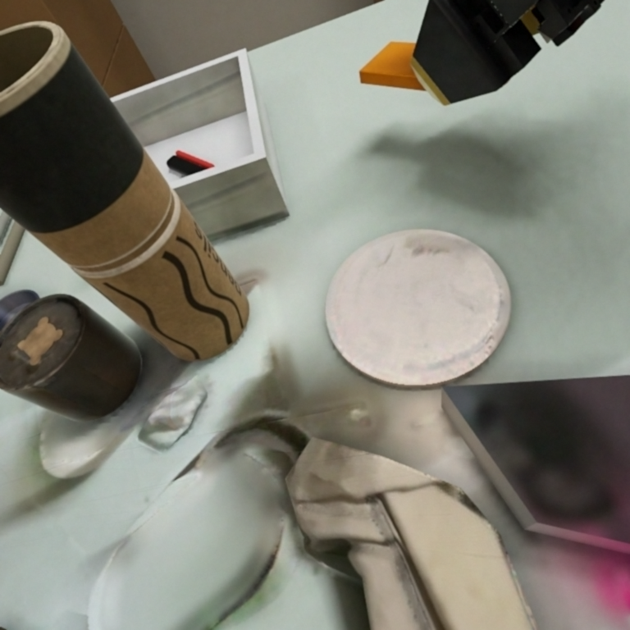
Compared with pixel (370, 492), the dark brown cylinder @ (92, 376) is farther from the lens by 51 millimeters.
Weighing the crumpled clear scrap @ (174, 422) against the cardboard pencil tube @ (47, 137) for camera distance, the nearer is the cardboard pencil tube.
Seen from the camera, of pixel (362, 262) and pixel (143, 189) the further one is pixel (362, 262).
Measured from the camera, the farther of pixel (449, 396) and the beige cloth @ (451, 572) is pixel (449, 396).
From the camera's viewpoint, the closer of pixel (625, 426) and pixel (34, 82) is pixel (34, 82).
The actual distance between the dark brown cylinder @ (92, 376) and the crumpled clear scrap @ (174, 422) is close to 57 millimeters.
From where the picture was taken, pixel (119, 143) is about 179 millimeters away.
